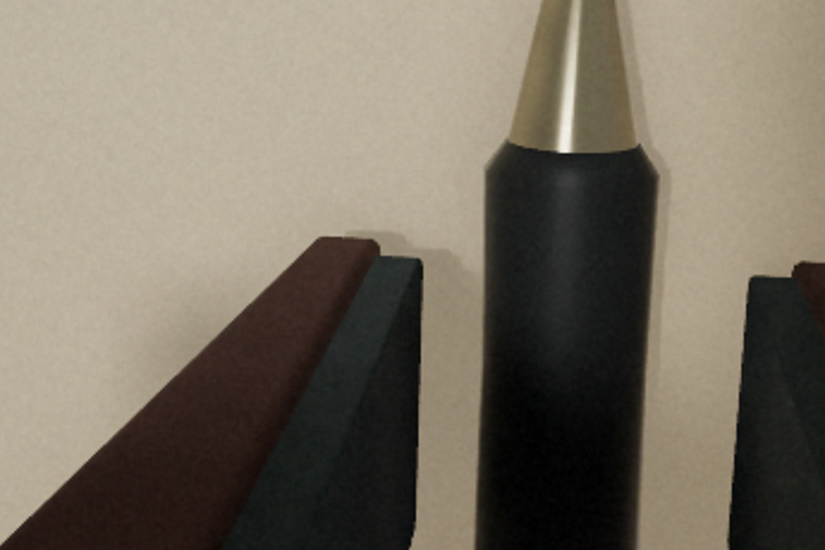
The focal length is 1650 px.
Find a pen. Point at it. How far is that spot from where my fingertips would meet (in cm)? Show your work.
Where the fingertips would meet: at (578, 413), depth ≈ 10.9 cm
Pen: at (579, 312), depth ≈ 10.5 cm
Ahead = object depth - fingertip depth = 10.5 - 10.9 = -0.4 cm
Right of the fingertips ≈ 0.0 cm
Down from the fingertips ≈ -0.7 cm
Total distance = √(ahead² + right² + down²) = √((-0.4)² + 0.0² + (-0.7)²) = 0.8 cm
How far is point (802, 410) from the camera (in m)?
0.082
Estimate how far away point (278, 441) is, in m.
0.075
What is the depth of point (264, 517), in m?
0.066
